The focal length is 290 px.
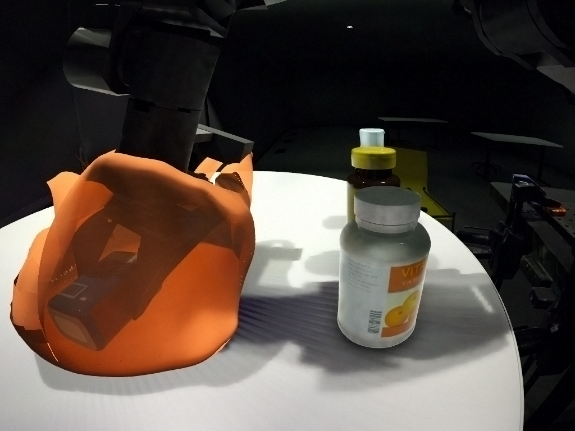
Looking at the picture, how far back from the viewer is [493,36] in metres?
0.168

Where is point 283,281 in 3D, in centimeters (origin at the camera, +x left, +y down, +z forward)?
(0.4, 5.9, 25.6)

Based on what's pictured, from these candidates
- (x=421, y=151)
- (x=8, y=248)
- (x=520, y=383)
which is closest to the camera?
(x=520, y=383)

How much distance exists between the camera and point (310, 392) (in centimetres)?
14.4

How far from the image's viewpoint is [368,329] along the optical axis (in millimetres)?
164

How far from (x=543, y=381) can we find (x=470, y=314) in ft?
5.121

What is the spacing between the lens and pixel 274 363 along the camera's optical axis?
0.547 feet

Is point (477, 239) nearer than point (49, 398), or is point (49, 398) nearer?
point (49, 398)

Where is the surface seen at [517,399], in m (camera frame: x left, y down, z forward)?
(-0.132, 0.106, 0.107)

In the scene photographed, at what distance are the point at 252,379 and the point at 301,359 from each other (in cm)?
3.3

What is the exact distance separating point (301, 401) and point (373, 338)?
5.9 centimetres

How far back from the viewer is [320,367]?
16.1cm

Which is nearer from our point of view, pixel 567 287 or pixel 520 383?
pixel 520 383

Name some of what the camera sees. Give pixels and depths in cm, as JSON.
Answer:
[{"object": "white pill bottle", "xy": [370, 305], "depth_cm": 15.8}]

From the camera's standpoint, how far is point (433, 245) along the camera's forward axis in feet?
0.965

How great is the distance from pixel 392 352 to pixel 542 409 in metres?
1.080

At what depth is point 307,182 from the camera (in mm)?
579

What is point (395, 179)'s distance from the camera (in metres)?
0.238
